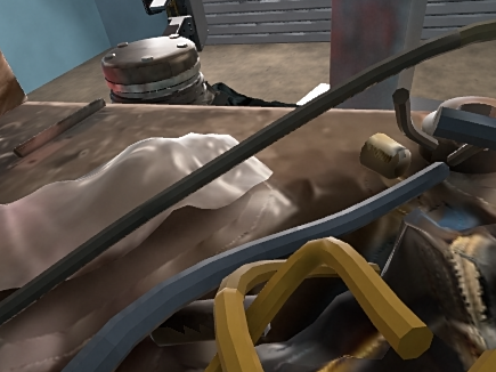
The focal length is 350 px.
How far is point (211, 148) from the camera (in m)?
0.14
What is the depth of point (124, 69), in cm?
39.6
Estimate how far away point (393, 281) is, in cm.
8.7
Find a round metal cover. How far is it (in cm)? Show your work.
Pixel: (136, 62)
Edges: (102, 72), (198, 56)
Span in pixels = √((198 - 102)² + (72 - 56)²) = 97 px
True span ≈ 11.5 cm
Depth = focal length × true span / span in pixels = 350 × 11.5 / 97 = 41.5 cm
